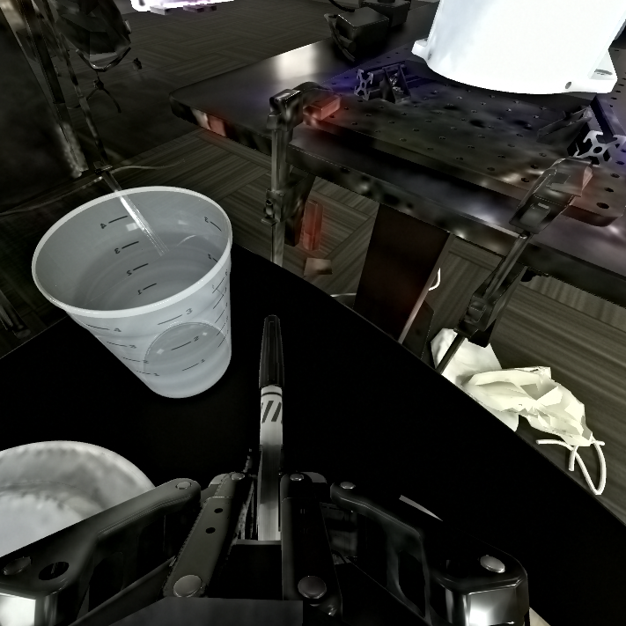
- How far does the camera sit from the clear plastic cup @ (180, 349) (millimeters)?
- approx. 171 mm
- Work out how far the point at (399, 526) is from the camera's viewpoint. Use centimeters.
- approx. 10.4 cm
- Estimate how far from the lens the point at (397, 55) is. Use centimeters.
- approx. 44.2 cm
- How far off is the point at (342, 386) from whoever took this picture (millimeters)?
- approx. 243 mm
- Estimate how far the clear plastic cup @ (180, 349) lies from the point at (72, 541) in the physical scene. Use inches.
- approx. 3.7 in
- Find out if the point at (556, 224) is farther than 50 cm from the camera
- no
